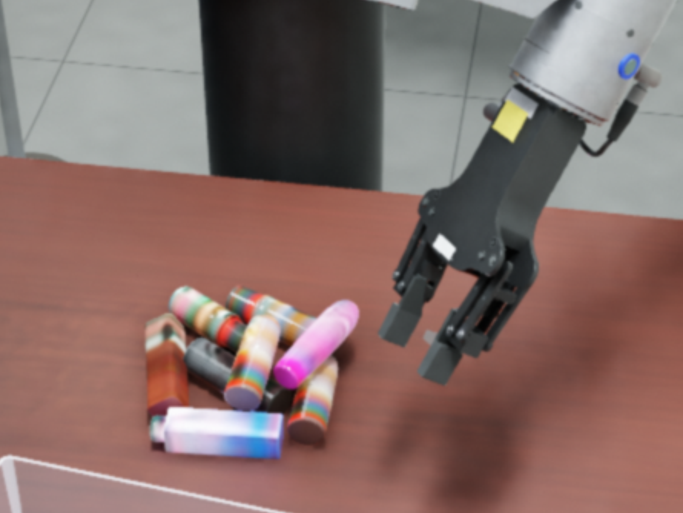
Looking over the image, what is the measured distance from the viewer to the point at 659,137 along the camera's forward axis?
97.76 inches

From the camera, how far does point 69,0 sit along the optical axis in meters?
2.753

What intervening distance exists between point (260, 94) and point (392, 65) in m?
1.433

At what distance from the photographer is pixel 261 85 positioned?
3.929ft

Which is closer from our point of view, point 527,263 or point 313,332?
point 527,263

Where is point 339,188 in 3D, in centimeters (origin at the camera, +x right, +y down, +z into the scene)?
(-0.1, -4.7, 121.2)

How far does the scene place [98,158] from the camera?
96.39 inches

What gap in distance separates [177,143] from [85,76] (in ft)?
0.723

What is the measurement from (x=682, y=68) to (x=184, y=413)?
1739 millimetres

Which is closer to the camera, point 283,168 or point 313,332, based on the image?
point 313,332

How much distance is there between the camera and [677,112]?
2.528 m

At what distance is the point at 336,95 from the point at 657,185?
126.9cm

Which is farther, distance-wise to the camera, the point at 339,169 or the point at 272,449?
the point at 339,169

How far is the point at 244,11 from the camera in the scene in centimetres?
116.4

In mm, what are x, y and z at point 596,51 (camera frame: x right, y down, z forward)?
(123, -99, 851)

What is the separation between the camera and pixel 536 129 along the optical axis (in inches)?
34.04

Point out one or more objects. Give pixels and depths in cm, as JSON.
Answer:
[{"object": "pink cylinder", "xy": [300, 363], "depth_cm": 102.7}]

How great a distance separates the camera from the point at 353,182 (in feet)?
4.161
